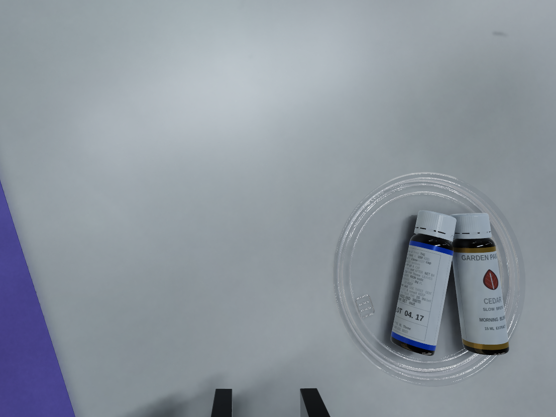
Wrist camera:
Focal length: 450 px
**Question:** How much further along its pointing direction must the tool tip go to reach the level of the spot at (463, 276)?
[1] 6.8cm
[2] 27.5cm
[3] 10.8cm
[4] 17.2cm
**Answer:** [1] 6.8cm

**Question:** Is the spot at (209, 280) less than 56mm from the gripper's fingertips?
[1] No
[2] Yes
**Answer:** [1] No

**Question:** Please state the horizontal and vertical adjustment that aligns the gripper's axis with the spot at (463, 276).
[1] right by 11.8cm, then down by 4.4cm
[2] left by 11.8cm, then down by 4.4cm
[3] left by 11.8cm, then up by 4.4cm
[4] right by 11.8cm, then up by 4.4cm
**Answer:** [4] right by 11.8cm, then up by 4.4cm

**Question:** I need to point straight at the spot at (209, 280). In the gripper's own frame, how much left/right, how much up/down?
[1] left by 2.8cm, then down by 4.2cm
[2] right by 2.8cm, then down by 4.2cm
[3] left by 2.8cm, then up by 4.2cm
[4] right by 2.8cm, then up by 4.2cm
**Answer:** [3] left by 2.8cm, then up by 4.2cm

